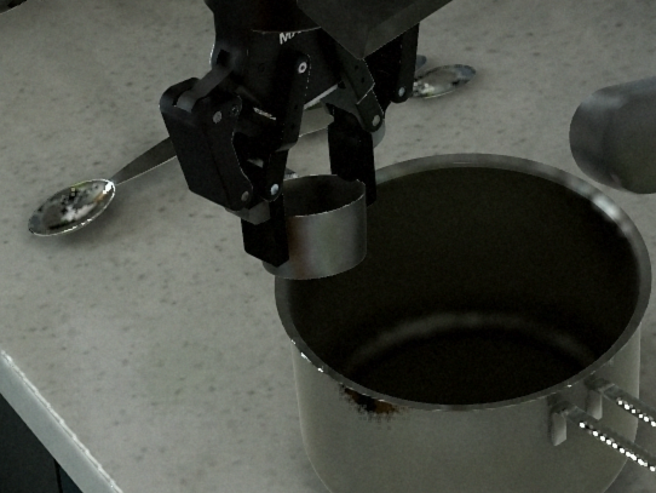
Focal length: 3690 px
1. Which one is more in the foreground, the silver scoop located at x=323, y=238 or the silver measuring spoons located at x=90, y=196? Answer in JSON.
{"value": "silver scoop"}
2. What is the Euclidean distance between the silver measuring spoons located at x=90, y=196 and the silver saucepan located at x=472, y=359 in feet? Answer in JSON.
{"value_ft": 0.8}
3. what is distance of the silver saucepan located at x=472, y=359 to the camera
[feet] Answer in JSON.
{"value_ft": 5.8}
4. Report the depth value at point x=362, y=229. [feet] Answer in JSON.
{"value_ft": 5.3}
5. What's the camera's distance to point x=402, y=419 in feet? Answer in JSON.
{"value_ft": 5.3}
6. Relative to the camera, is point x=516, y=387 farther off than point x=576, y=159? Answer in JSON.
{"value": true}
